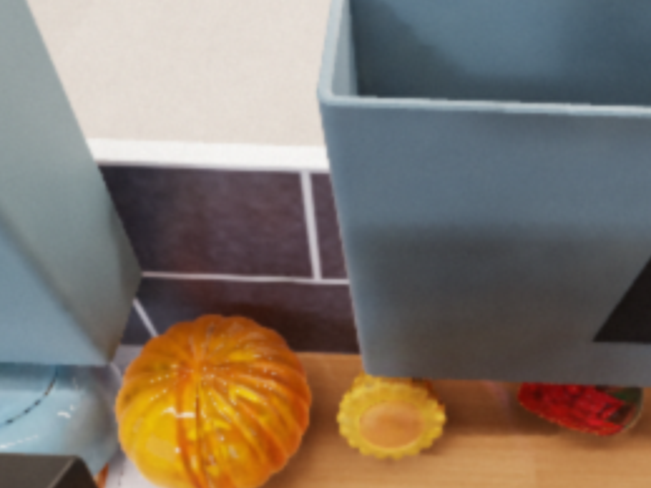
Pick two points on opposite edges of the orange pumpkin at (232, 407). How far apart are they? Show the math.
Actual span ≈ 6.2 cm
Endpoints: (115, 407), (309, 407)
Span in pixels = 309 - 115 = 194 px
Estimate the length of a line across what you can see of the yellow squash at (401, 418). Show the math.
Actual span ≈ 3.8 cm
Endpoints: (339, 410), (444, 424)
Span in pixels = √((444 - 339)² + (424 - 410)²) = 106 px
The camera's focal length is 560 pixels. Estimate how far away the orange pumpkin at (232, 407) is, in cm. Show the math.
Depth = focal length × actual span / span in pixels = 560 × 6.2 / 194 = 17.9 cm
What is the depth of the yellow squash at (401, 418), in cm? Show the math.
Depth = focal length × actual span / span in pixels = 560 × 3.8 / 106 = 20.1 cm
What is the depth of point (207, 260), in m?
0.19
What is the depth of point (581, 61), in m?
0.12
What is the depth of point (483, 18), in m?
0.12
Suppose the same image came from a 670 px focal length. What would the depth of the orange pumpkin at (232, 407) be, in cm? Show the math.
Depth = focal length × actual span / span in pixels = 670 × 6.2 / 194 = 21.4 cm
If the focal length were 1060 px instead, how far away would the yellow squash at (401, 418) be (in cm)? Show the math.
Depth = focal length × actual span / span in pixels = 1060 × 3.8 / 106 = 38.0 cm
